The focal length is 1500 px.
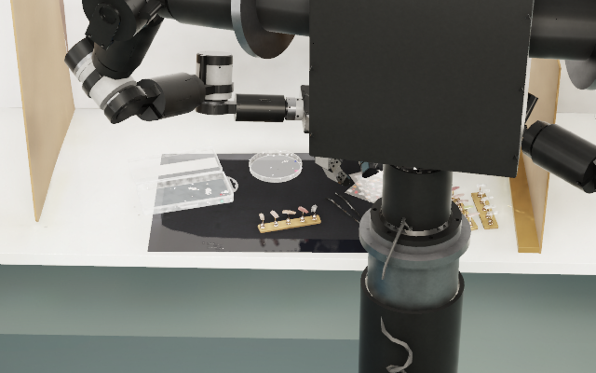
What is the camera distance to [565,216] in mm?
2731

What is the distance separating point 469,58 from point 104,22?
0.540 m

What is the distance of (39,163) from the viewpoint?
2725mm

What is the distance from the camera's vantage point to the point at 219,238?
2.675 m

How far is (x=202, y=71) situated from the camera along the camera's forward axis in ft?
8.660

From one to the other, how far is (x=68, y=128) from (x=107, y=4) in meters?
0.909

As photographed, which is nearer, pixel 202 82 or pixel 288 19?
pixel 288 19

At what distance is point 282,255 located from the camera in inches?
103.69

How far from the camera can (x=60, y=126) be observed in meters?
2.923

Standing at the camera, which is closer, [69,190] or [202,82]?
[202,82]

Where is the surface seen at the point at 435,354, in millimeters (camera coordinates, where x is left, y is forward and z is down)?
(-207, 2256, 253)

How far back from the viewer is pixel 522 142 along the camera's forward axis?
2.380 meters

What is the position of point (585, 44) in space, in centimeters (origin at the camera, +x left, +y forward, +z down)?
(-37.5, 195.9, -18.5)

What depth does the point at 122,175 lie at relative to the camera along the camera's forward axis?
284.7cm

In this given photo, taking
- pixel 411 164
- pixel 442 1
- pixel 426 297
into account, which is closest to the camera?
pixel 442 1

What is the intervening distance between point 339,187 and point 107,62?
0.614 meters

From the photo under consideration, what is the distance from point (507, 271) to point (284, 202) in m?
0.433
